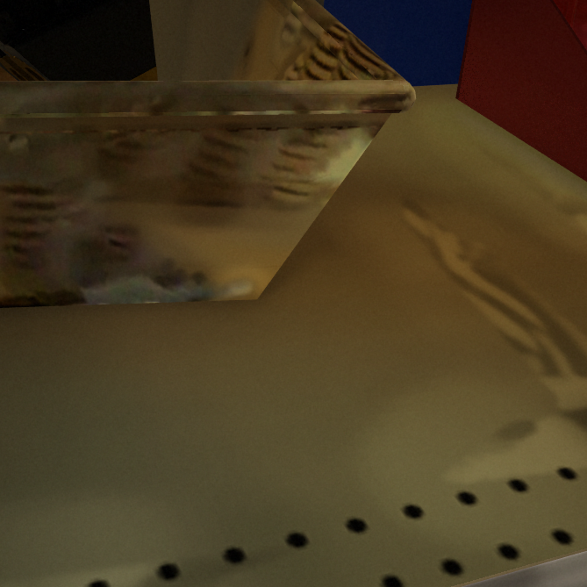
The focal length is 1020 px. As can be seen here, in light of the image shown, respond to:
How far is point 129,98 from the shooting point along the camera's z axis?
12.19 inches

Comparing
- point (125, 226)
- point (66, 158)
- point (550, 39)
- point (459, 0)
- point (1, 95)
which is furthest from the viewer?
point (459, 0)

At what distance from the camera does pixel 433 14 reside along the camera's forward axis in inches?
23.70

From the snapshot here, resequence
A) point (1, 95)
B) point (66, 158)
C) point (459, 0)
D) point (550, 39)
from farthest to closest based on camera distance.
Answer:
point (459, 0), point (550, 39), point (66, 158), point (1, 95)

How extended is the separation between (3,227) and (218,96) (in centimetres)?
8.4

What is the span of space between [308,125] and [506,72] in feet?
0.852

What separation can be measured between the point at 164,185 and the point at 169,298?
0.051 meters

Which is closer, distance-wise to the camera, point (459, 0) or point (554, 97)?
point (554, 97)

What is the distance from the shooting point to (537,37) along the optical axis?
533 millimetres

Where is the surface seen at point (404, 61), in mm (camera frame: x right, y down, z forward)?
(67, -139, 610)

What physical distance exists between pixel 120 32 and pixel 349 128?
12.3 centimetres

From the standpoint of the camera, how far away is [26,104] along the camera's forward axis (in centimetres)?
30.2

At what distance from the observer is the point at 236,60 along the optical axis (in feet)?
1.594

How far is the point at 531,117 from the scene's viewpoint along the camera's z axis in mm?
547

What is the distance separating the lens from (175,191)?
341 mm

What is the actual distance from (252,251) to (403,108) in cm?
7.5

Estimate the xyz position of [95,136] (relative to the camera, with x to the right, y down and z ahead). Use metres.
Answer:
(-0.062, -0.049, 0.319)

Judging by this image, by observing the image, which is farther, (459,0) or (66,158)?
(459,0)

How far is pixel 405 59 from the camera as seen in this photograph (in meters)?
0.609

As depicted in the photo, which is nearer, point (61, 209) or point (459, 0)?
point (61, 209)

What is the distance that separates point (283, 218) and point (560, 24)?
23.5cm

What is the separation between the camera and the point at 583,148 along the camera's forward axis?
0.512 meters

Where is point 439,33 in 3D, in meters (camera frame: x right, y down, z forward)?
(0.087, -0.156, 0.610)
